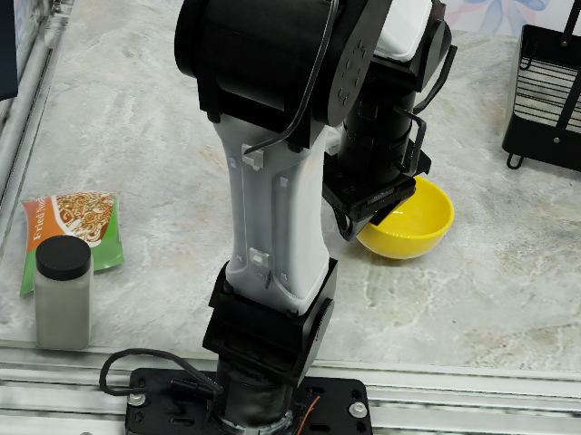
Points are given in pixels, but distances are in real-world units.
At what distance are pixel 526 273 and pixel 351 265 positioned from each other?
7.54 inches

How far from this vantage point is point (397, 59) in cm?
66.7

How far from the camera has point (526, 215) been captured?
105.4 centimetres

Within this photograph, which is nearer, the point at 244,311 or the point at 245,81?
the point at 245,81

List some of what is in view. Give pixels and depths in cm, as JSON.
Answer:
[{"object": "jar", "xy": [71, 307], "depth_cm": 76.3}, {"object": "black dish rack", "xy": [524, 143], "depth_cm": 109.7}]

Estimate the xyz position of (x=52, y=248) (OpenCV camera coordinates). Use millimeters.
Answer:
(-197, 26, 755)

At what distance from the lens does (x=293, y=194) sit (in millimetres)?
546

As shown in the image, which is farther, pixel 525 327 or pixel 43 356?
pixel 525 327

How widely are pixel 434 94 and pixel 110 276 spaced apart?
0.352 m

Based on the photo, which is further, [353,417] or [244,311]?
[353,417]

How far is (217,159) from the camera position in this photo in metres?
1.053

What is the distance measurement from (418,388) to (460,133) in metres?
0.436

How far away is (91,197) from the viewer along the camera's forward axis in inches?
34.59

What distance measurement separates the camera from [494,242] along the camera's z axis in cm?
100.4

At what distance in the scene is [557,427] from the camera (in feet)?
2.653

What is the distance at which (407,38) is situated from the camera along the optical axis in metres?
0.652

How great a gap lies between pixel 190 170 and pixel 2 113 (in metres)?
0.284

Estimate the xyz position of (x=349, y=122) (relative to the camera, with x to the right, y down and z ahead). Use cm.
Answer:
(5.1, -8.1, 77.7)
